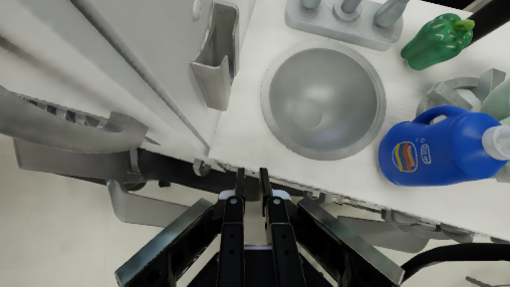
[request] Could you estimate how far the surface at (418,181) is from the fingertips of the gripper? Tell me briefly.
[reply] About 6.6in from the surface at (418,181).
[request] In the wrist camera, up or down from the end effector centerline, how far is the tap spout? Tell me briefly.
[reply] Estimate: 5.7in up.
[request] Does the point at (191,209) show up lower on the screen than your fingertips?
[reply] Yes.
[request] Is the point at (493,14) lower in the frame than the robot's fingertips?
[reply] No.
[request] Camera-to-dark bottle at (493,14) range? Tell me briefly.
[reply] That's 8.9in.
